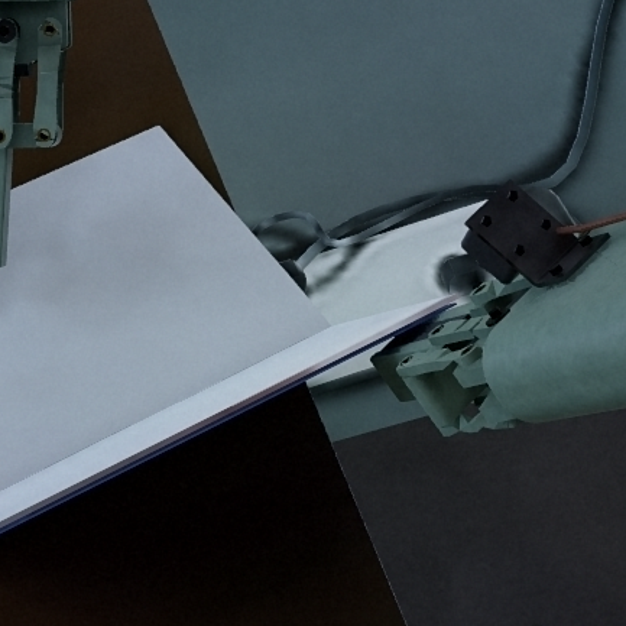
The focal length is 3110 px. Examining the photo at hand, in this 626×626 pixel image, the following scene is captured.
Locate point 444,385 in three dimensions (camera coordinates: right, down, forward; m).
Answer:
(0.050, 0.027, 1.176)

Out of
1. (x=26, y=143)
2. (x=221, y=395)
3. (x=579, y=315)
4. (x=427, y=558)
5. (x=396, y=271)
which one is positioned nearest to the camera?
(x=579, y=315)

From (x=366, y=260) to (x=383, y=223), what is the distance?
0.03 m

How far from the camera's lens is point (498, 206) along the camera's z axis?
1.13m

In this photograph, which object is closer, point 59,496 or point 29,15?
point 59,496

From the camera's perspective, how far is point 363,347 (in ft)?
4.00

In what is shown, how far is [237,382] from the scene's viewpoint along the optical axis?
51.09 inches

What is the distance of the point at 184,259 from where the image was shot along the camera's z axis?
4.588 ft

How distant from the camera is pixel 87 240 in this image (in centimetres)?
140.7

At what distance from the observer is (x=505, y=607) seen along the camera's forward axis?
1754 mm

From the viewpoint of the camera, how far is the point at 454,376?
1.18m

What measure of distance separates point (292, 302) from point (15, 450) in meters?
0.14

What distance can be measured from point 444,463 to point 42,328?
1.640 ft

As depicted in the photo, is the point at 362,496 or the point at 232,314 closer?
the point at 232,314

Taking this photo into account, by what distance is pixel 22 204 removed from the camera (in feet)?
4.67

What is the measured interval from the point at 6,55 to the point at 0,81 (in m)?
0.01

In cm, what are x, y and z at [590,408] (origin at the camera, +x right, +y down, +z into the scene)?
(9.7, 3.3, 108.8)

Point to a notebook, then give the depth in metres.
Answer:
(70, 360), 1.360 metres
